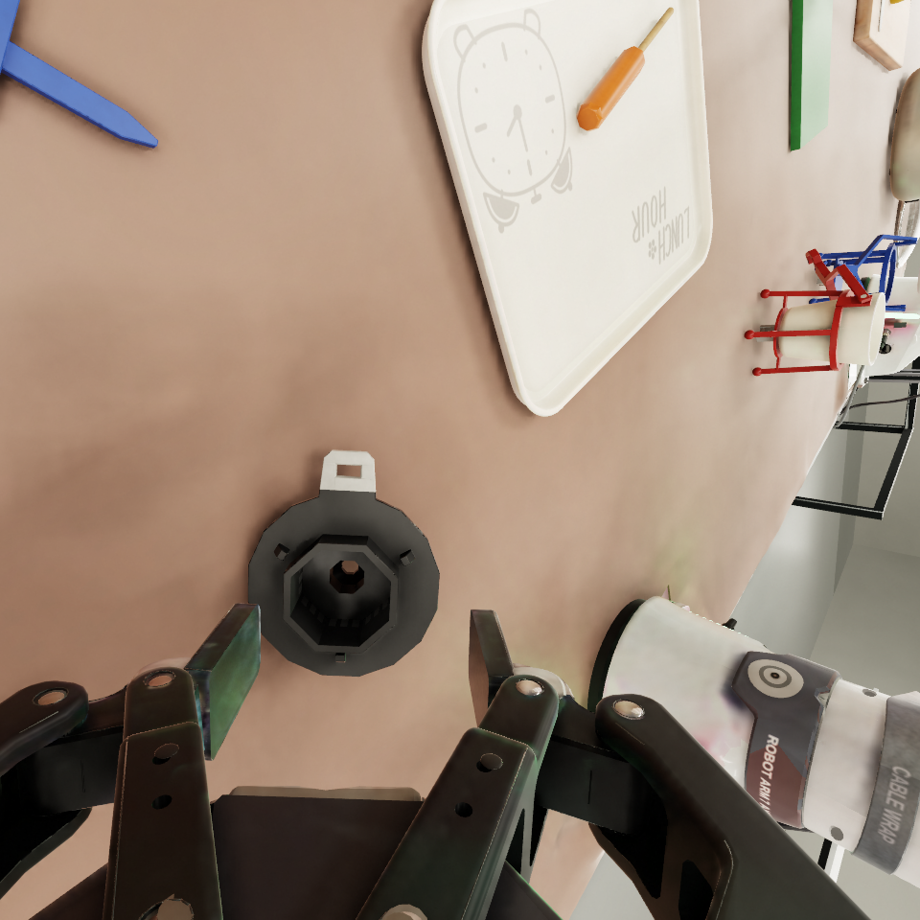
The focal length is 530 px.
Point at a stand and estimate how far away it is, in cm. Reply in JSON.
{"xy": [807, 80], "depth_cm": 60.3}
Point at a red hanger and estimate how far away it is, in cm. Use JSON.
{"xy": [827, 280], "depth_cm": 61.9}
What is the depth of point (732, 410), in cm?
62.4
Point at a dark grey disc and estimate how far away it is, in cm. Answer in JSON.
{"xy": [303, 611], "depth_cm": 21.9}
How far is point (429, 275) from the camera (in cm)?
26.6
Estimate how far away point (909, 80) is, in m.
1.038
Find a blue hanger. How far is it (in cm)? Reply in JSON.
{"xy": [857, 263], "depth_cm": 71.8}
